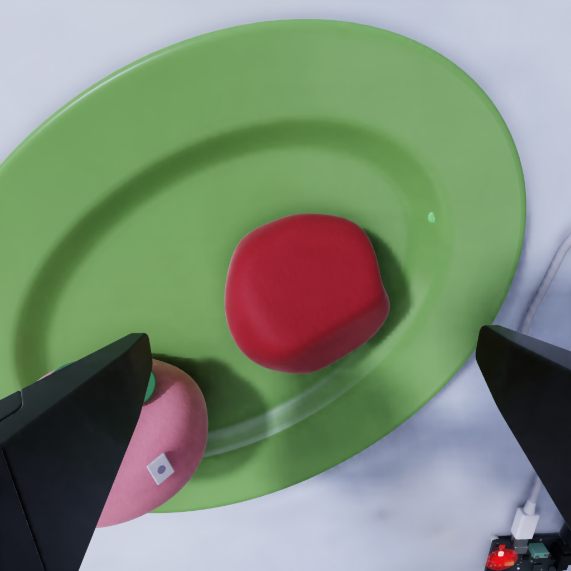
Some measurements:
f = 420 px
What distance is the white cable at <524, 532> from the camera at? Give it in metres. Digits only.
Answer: 0.222
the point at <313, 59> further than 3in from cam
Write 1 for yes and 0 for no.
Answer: 1
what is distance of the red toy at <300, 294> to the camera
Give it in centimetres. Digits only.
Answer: 11.9
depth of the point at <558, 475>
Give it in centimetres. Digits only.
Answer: 8.3
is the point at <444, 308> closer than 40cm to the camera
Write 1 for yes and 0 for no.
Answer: 1
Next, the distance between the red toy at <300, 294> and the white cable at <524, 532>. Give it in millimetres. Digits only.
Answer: 206
